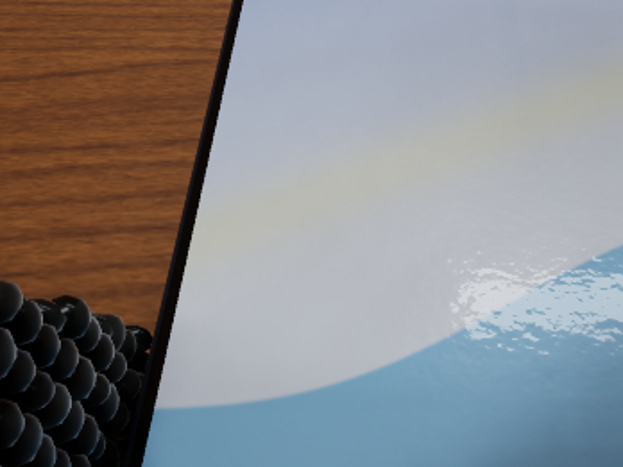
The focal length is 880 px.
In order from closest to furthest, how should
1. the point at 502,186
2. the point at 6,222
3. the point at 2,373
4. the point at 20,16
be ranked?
the point at 2,373
the point at 502,186
the point at 6,222
the point at 20,16

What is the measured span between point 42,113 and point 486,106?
0.395ft

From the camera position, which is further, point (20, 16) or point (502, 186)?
point (20, 16)

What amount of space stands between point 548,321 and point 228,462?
1.39 inches

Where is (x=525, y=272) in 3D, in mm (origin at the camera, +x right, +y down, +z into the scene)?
(23, 4, 94)

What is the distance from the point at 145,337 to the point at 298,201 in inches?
0.94

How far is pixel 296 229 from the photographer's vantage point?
10.1 centimetres

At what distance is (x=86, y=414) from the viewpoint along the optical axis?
77 millimetres

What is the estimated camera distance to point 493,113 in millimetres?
114

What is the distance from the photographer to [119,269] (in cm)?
16.5

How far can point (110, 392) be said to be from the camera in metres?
0.08

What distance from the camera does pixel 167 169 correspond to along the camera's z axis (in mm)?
186

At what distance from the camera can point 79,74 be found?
0.700 ft

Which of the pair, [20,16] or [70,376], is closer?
[70,376]

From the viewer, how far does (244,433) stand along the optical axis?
0.268 ft

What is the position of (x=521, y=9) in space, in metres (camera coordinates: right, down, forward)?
(0.032, -0.034, 0.132)

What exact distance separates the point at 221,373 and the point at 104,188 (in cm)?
10.3

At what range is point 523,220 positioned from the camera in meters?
0.10

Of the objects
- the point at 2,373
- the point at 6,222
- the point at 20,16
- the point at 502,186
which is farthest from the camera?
the point at 20,16

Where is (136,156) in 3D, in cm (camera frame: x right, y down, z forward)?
(-3.6, -1.6, 18.9)

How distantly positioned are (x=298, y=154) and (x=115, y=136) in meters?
0.09

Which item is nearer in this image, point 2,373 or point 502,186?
point 2,373
